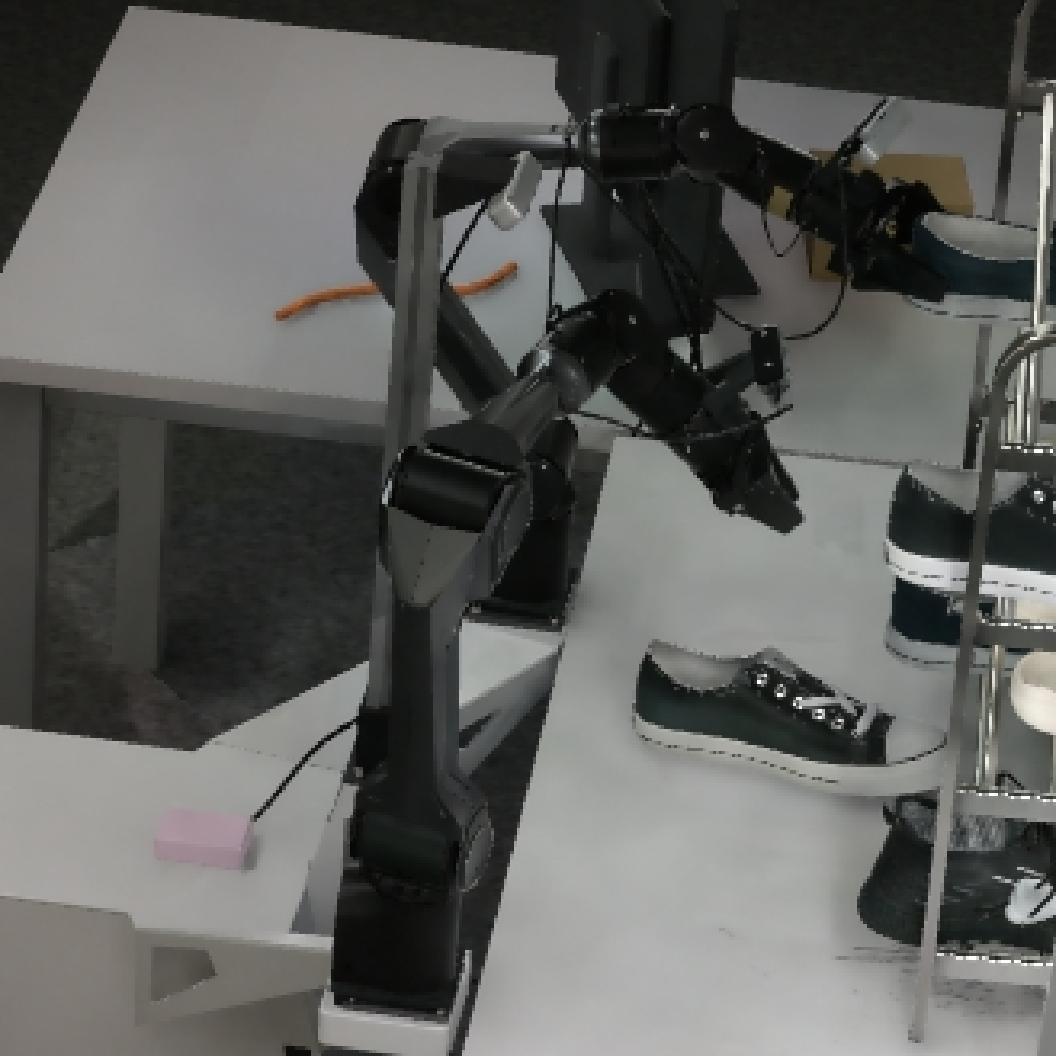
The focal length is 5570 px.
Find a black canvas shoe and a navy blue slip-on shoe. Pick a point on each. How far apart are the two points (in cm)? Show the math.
Black canvas shoe: pixel (678, 710), depth ≈ 455.5 cm
Navy blue slip-on shoe: pixel (977, 293), depth ≈ 449.0 cm
Offset across the image ≈ 41.6 cm
Depth offset = 455.5 - 449.0 = 6.5 cm
Straight-line distance = sqrt(offset across the image^2 + depth offset^2) = sqrt(41.6^2 + 6.5^2) = 42.1 cm
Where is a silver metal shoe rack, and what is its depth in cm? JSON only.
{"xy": [967, 964], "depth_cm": 421.0}
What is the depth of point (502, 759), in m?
5.973
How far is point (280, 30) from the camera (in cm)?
574.9
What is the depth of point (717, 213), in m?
5.065
